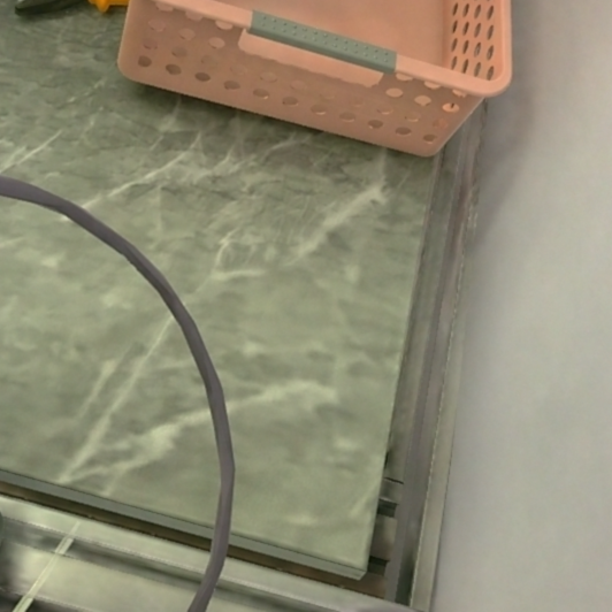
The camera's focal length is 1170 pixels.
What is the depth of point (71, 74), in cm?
66.7
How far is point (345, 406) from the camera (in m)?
0.593
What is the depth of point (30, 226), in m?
0.609
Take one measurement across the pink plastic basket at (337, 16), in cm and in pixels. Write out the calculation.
Actual span ≈ 21.1 cm
Edge pixels: (126, 16), (510, 16)
Apparent span = 510 - 126 = 384 px
